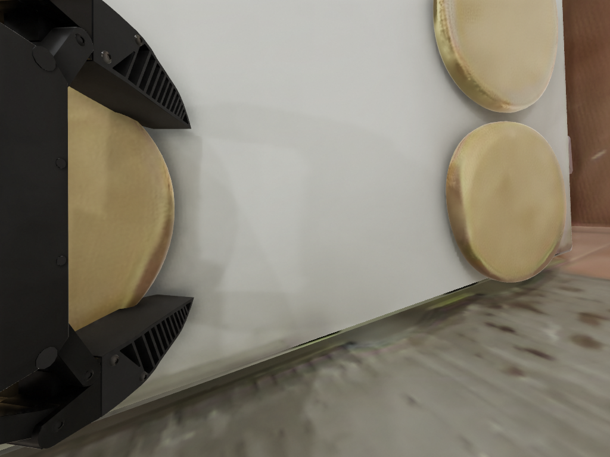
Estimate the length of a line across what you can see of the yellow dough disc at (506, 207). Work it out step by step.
Actual size ≈ 14.4 cm
Edges: (496, 122), (516, 281)
Apparent size = √((516 − 496)² + (281 − 122)²) = 160 px
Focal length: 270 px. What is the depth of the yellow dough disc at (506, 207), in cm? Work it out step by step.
Distance from the camera = focal length × actual size ÷ apparent size = 270 × 14.4 ÷ 160 = 24.3 cm
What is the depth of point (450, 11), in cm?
20.9
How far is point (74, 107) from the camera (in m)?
0.125
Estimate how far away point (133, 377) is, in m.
0.110
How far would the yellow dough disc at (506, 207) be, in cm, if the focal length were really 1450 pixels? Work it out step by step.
Distance from the camera = focal length × actual size ÷ apparent size = 1450 × 14.4 ÷ 160 = 130.5 cm
